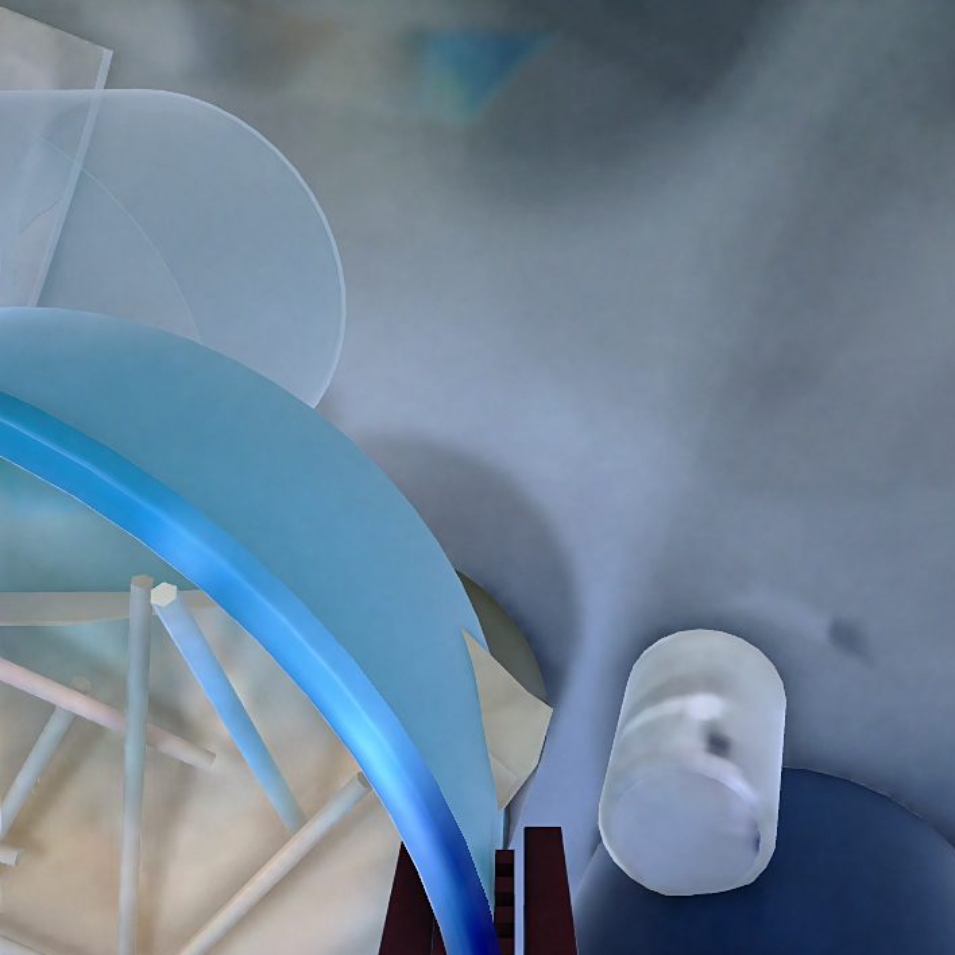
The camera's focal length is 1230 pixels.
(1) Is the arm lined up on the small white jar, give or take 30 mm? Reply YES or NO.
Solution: NO
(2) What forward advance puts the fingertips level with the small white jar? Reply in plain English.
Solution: 116 mm along the approach axis.
